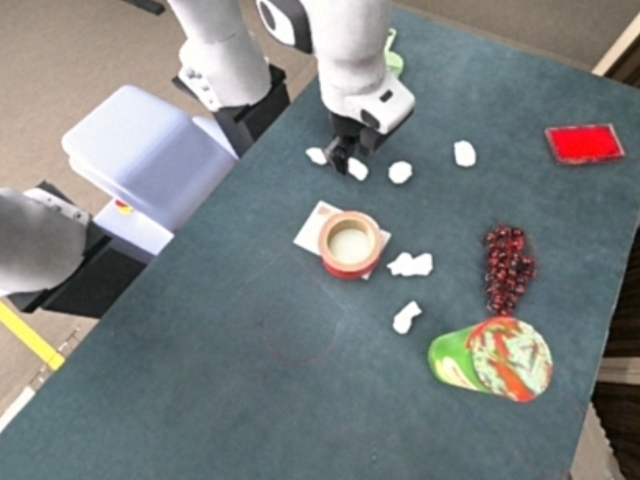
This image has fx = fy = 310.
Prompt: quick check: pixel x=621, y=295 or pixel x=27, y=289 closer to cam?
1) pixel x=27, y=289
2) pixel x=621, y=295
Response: 1)

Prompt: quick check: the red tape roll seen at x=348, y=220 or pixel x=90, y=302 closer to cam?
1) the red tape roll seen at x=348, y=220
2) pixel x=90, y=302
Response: 1)

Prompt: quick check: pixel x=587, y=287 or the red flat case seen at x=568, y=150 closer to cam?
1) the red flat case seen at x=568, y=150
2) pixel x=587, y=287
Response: 2)

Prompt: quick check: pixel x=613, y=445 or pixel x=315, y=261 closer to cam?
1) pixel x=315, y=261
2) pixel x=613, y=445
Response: 1)

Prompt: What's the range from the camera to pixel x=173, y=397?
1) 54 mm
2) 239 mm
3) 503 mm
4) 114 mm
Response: 3)

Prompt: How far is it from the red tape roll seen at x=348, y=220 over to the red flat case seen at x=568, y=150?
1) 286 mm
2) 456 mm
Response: 2)

